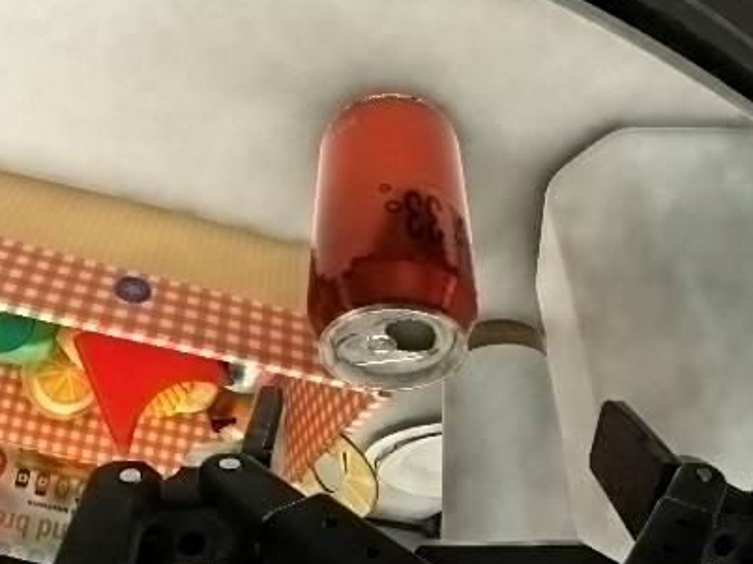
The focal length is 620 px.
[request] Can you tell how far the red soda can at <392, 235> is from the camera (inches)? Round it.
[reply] Approximately 8 in.
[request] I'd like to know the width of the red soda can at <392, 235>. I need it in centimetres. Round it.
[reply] Approximately 6 cm.
